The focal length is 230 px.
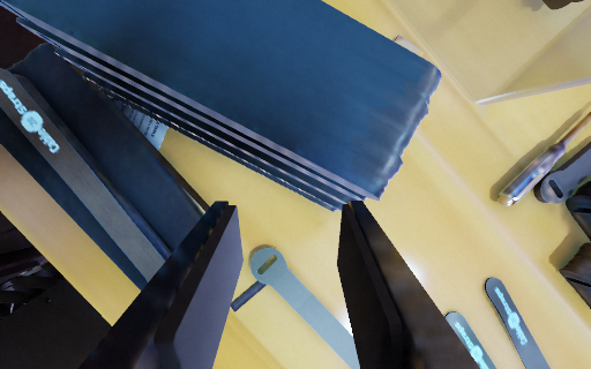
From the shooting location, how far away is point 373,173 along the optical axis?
0.340 ft

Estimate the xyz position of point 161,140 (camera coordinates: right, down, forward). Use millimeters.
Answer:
(-110, -36, 188)

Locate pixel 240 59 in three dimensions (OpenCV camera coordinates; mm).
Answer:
(-24, -55, 100)

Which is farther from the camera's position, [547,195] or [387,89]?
[547,195]

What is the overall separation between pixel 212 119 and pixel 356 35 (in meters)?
0.079

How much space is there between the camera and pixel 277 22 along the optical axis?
0.334 feet

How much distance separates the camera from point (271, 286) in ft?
0.615

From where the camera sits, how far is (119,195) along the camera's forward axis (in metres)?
0.162

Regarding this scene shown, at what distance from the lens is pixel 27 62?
163 mm

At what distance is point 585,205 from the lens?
7.85 inches

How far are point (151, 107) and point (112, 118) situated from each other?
0.140 feet

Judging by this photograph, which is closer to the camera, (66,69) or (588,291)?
(66,69)

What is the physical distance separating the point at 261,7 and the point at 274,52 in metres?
0.021

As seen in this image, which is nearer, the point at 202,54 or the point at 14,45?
the point at 202,54

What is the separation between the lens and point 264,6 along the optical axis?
10.1 centimetres

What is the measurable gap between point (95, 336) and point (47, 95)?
0.460 meters

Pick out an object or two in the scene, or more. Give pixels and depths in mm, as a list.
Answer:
- strap (309,313): 192 mm
- small screwdriver (509,193): 198 mm

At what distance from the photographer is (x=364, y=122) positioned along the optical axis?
0.104m
